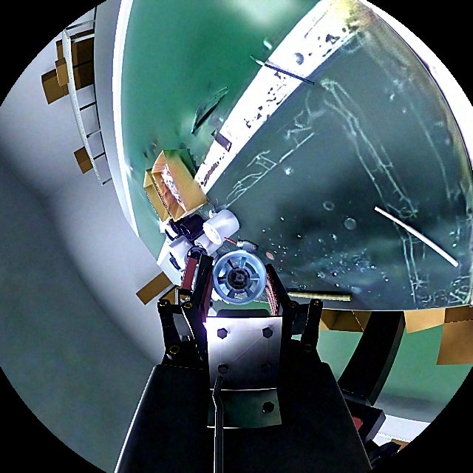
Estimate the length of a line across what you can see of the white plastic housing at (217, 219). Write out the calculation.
Actual size ≈ 7.2 cm
Opposite edges: (205, 232), (228, 209)
Size in the image = √((228 − 205)² + (232 − 209)²) = 33 px
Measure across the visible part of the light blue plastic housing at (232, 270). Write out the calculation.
Actual size ≈ 5.5 cm
Opposite edges: (212, 269), (266, 274)
Size in the image = √((266 − 212)² + (274 − 269)²) = 54 px
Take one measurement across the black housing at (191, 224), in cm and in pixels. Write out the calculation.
Actual size ≈ 5.5 cm
Opposite edges: (187, 218), (199, 234)
Size in the image = √((199 − 187)² + (234 − 218)²) = 20 px
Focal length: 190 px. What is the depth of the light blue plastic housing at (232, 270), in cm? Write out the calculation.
Depth = focal length × actual size / size in the image = 190 × 5.5 / 54 = 19.4 cm
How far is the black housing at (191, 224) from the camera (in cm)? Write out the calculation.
Depth = focal length × actual size / size in the image = 190 × 5.5 / 20 = 52.2 cm
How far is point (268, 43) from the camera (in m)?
0.137
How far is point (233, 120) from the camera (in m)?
0.237
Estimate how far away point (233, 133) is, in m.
0.254
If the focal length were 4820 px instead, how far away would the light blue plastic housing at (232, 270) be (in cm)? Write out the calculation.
Depth = focal length × actual size / size in the image = 4820 × 5.5 / 54 = 490.9 cm
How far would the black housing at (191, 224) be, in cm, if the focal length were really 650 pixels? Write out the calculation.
Depth = focal length × actual size / size in the image = 650 × 5.5 / 20 = 178.8 cm
